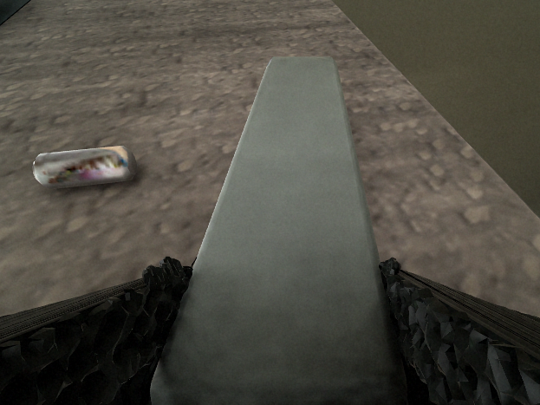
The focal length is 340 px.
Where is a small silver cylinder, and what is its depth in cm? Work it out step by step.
Pixel: (49, 176)
Edges: (82, 149), (86, 185)
Size in the image = sqrt((86 - 82)**2 + (185 - 149)**2) = 36 px
Physical size ~ 1.6 cm
Depth = focal length * physical size / size in the image = 340 * 1.6 / 36 = 15.1 cm
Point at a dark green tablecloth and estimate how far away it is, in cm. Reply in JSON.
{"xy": [13, 2], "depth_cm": 35.3}
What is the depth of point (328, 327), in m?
0.060
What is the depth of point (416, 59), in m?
0.650
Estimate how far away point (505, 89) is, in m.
0.757
